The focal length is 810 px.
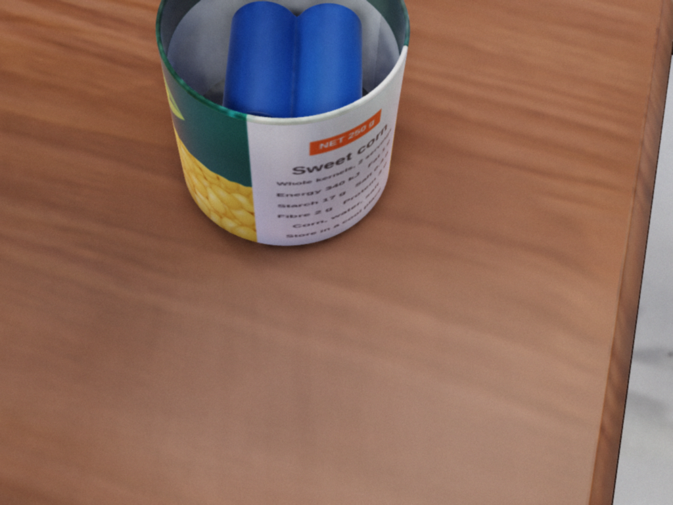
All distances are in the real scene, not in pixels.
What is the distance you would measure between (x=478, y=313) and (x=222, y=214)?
0.077 m

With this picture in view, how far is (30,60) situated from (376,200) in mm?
125

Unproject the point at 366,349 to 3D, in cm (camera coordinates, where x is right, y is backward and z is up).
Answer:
(0.8, -21.9, -2.6)

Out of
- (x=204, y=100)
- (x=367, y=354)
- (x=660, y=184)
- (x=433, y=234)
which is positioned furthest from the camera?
(x=660, y=184)

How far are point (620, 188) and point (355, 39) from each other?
0.096 metres

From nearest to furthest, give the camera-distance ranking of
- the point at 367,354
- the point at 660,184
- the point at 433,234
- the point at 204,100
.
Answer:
1. the point at 204,100
2. the point at 367,354
3. the point at 433,234
4. the point at 660,184

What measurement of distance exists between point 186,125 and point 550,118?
0.122 m

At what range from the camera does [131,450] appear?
0.664 feet

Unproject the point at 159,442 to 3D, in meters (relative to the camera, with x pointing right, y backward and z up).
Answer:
(-0.044, -0.204, -0.048)

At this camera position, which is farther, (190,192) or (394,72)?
(190,192)

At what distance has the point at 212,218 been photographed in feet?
0.769

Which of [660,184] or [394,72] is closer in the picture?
[394,72]

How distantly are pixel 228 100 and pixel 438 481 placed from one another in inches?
4.28

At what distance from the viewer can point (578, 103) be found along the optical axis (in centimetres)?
26.6

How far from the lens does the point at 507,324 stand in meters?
0.224

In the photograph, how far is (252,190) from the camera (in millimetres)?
210

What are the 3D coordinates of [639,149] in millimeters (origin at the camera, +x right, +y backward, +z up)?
(96, -257, 33)

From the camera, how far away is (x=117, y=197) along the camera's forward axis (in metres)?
0.240

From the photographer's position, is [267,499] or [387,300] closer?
[267,499]

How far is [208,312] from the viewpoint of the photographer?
0.223m

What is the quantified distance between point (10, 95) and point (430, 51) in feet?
0.452

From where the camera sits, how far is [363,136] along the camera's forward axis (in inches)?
7.96

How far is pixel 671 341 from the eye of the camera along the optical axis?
105.6 centimetres
